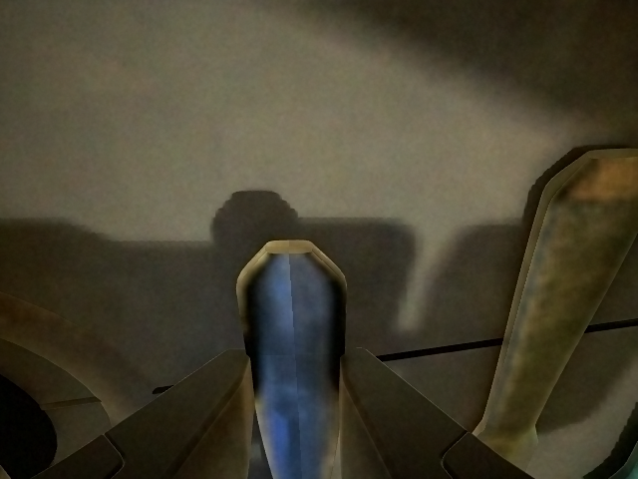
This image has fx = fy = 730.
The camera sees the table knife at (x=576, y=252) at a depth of 11.9 cm.
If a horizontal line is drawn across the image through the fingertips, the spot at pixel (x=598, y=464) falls below it.
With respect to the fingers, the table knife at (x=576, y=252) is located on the right.
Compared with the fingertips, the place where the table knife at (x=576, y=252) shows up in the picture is higher.
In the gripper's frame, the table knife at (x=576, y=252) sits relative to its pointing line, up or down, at 1.5 cm up.
